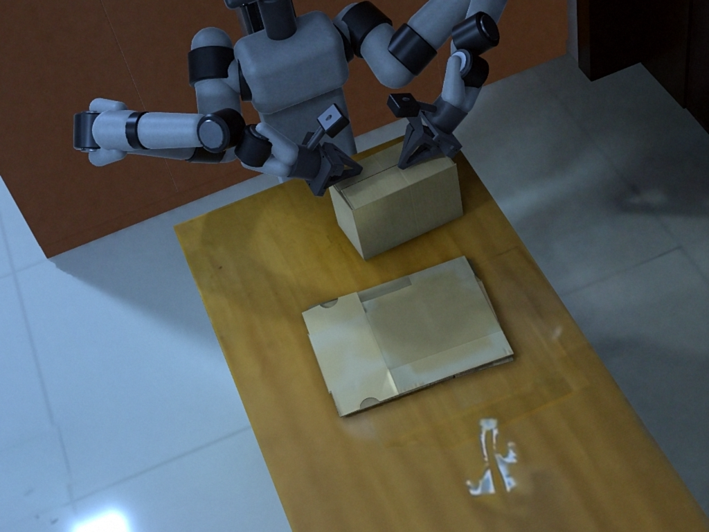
[INFO] pixel (393, 219) depth estimate: 6.7 feet.
[INFO] camera depth of pixel (415, 206): 6.7 feet.
[INFO] more distant: pixel (281, 161) or pixel (317, 89): Pixel (317, 89).
[INFO] pixel (281, 161) distance from pixel (317, 89): 1.3 feet.
[INFO] pixel (358, 460) depth value: 6.0 feet.
[INFO] pixel (407, 312) ↔ pixel (415, 206) distance: 0.6 feet.
[INFO] pixel (407, 312) observed depth: 6.5 feet.
[INFO] range to pixel (292, 352): 6.5 feet.
